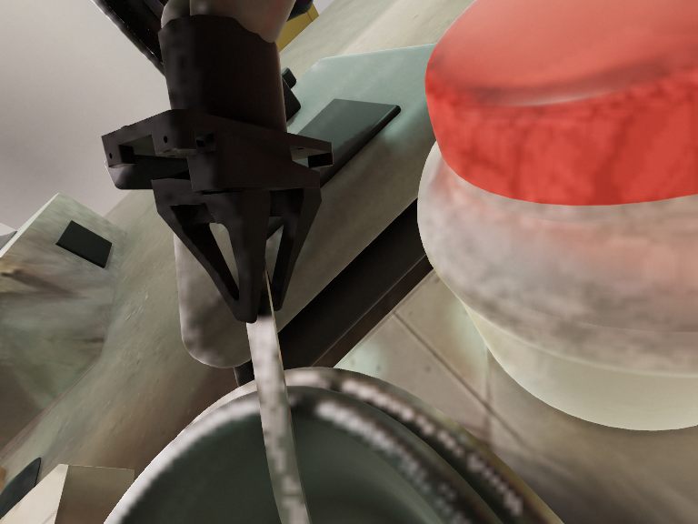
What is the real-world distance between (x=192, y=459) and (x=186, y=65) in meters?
0.25

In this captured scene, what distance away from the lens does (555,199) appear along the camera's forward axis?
81 mm

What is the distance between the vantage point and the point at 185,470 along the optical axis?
0.21 metres

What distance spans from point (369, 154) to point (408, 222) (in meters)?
0.09

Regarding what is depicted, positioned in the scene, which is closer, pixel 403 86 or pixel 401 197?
pixel 401 197

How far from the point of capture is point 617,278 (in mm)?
79

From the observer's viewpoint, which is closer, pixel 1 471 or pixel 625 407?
pixel 625 407

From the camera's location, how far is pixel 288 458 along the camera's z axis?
16.7 cm

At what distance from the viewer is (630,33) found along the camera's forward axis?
0.07 metres

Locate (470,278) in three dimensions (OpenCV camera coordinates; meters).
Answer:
(0.047, 0.006, 0.113)

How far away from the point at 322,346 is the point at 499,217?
0.926 ft

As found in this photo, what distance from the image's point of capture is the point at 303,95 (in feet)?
1.69

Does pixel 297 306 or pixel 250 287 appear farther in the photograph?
pixel 297 306

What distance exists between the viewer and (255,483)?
0.23 metres

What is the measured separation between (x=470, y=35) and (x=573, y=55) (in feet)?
0.15

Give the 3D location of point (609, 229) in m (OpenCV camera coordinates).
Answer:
(0.070, -0.009, 0.079)

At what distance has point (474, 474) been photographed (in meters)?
0.12
